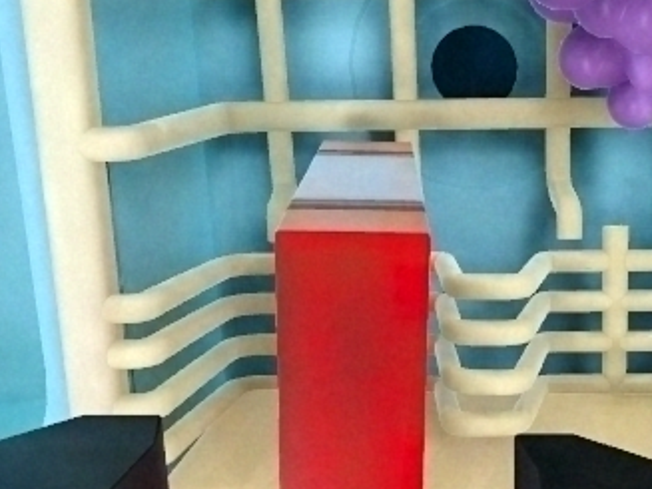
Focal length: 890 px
- How far away from the viewer does the surface at (499, 296) sit?
a: 3 in
b: 10 in
c: 5 in
- c: 5 in
- From the camera, how far is the surface at (555, 446)?
a: 5 in
b: 3 in
- b: 3 in
- what is distance of the surface at (260, 298) to the camera
a: 5 in
b: 7 in
- b: 7 in
